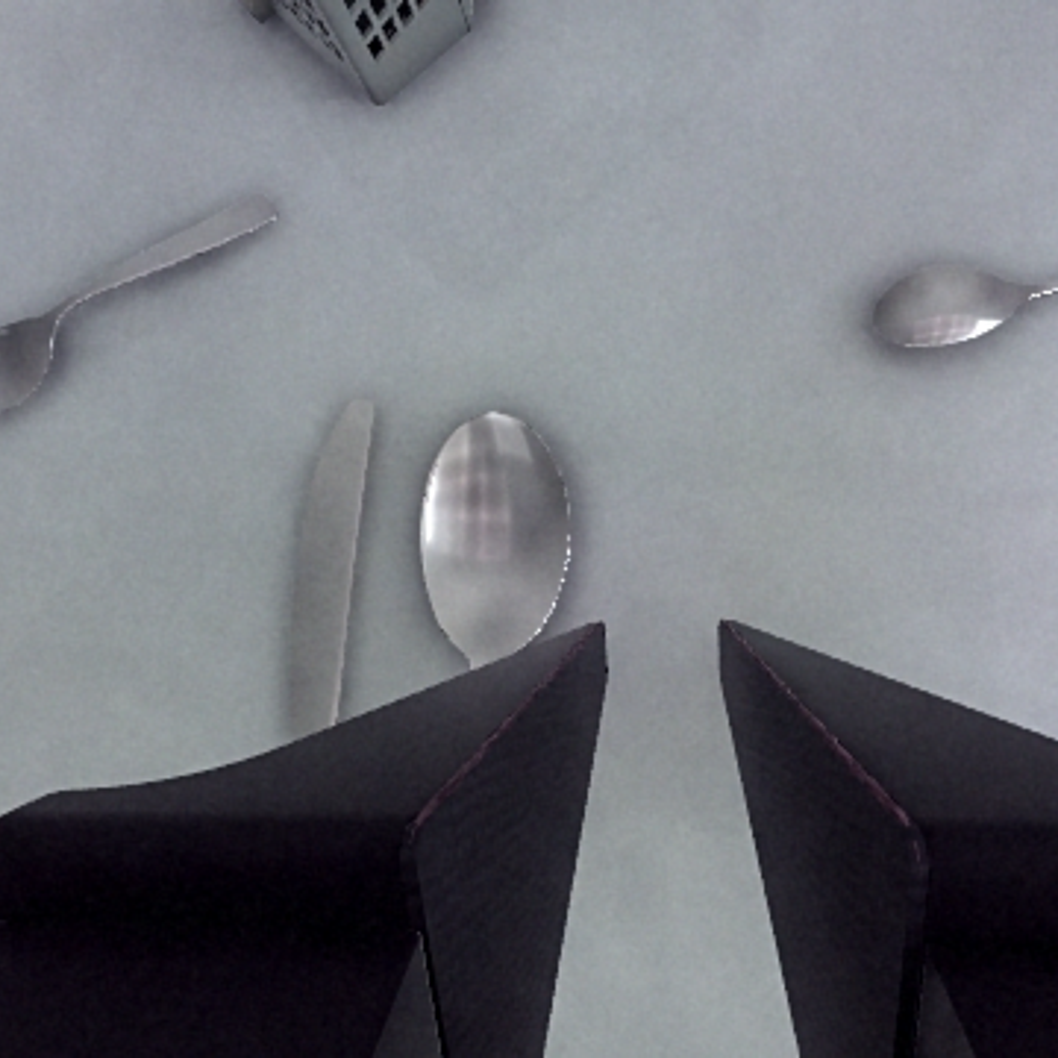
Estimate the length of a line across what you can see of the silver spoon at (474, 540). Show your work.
Real size ≈ 4.4 cm
Edge pixels: (420, 540), (569, 540)
Size in the image = 569 - 420 = 149 px
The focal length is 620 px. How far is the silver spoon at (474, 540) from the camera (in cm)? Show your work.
Distance from the camera = focal length × real size / size in the image = 620 × 4.4 / 149 = 18.3 cm
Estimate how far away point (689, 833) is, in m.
0.172
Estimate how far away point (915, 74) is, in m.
0.203
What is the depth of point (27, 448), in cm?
20.8
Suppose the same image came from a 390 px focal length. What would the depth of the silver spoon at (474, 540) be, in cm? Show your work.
Distance from the camera = focal length × real size / size in the image = 390 × 4.4 / 149 = 11.5 cm
